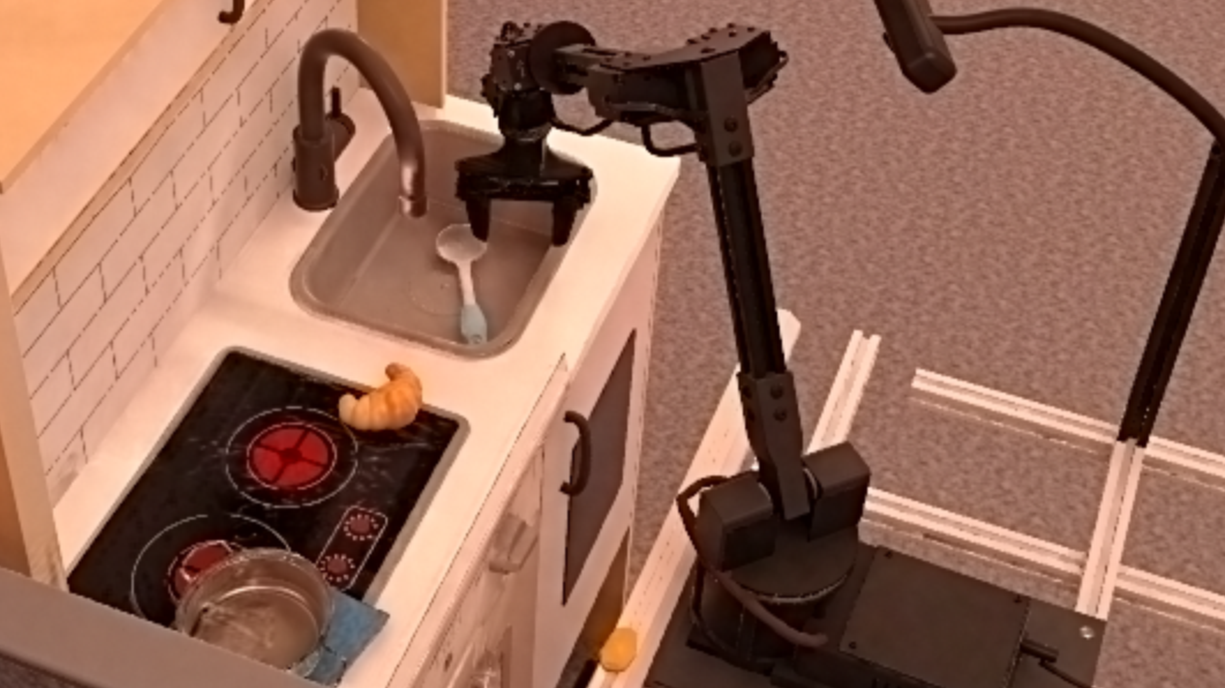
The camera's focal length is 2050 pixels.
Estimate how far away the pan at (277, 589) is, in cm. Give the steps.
True span ≈ 10.4 cm
Edges: (180, 572), (329, 626)
Span in the image = √((329 - 180)² + (626 - 572)²) = 158 px
Distance = focal length × true span / span in the image = 2050 × 10.4 / 158 = 134.9 cm
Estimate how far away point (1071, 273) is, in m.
2.47
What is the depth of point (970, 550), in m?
1.40
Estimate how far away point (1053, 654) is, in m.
1.24
